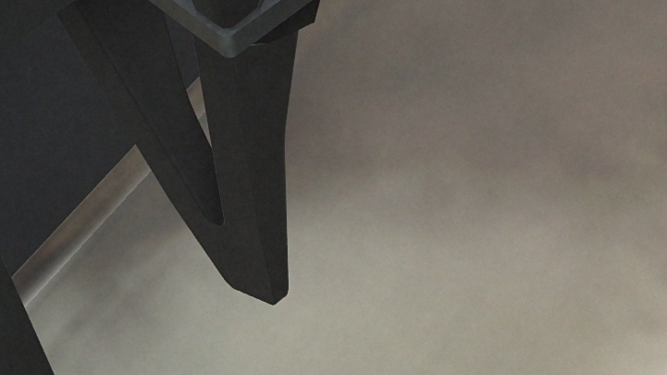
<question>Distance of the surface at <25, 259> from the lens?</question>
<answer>41.6 inches</answer>
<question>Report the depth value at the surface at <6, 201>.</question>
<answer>42.3 inches</answer>
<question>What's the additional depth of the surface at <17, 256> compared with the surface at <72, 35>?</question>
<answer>27.1 inches</answer>
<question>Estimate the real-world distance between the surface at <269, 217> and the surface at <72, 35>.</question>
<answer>1.8 inches</answer>
